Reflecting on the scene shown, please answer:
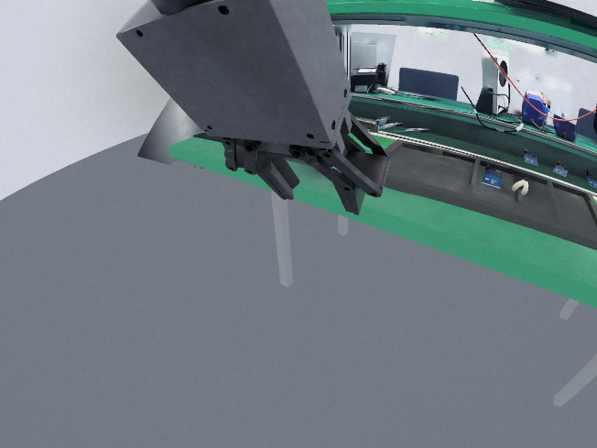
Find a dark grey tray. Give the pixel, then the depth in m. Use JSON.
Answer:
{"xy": [546, 200], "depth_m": 0.423}

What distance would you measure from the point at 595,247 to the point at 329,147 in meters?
0.463

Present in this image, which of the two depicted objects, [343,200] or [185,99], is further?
[343,200]

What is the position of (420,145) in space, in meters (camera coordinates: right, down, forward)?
(0.267, -0.172, 0.615)

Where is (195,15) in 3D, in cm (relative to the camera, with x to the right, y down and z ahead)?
(-3.9, -7.6, 9.0)

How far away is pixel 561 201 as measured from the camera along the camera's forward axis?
41.9 cm

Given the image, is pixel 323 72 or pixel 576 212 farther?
pixel 576 212

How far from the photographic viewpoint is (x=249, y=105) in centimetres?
14.1

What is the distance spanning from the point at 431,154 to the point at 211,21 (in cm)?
60.3

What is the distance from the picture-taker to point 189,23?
95 millimetres

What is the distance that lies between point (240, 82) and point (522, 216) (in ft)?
1.422

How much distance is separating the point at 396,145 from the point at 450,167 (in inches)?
5.01

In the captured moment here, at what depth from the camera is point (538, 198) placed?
43.0 cm

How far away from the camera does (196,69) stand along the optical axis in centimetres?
12.3

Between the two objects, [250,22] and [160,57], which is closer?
[250,22]

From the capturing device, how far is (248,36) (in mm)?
95

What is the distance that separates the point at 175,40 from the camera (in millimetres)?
106

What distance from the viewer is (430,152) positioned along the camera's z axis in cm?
60.2
